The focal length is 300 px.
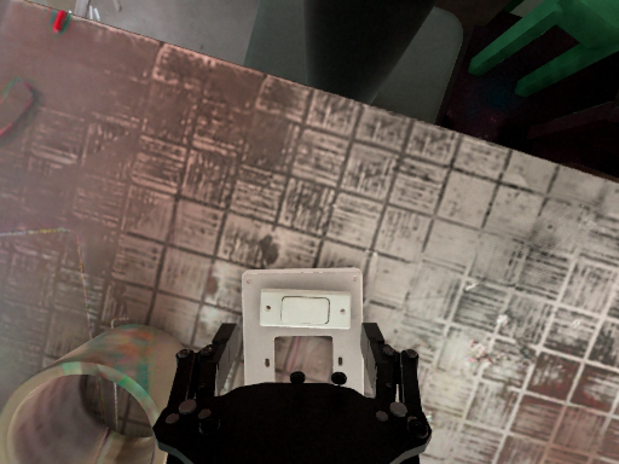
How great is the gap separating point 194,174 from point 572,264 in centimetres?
26.1

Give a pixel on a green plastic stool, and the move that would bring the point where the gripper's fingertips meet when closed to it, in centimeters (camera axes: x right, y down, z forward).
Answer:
(596, 40), offset (51.5, -39.8, 35.9)

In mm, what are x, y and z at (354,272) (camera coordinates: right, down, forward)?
(29, 26, 193)

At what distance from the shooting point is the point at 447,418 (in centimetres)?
21.6

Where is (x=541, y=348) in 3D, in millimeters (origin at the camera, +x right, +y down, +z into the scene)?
(162, 82, 209)

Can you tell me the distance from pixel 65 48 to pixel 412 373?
0.886 ft

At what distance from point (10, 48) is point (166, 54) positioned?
9.8 cm

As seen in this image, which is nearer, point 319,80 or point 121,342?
point 121,342

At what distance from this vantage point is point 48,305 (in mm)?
207

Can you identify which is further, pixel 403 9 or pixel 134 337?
pixel 403 9

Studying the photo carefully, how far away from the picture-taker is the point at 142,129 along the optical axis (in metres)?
0.193

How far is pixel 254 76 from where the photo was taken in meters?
0.189

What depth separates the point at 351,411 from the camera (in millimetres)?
103

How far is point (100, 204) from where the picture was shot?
0.199 metres

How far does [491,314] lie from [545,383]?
6.6 cm

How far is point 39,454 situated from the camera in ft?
0.572

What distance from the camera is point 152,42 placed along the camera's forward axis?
0.613 ft
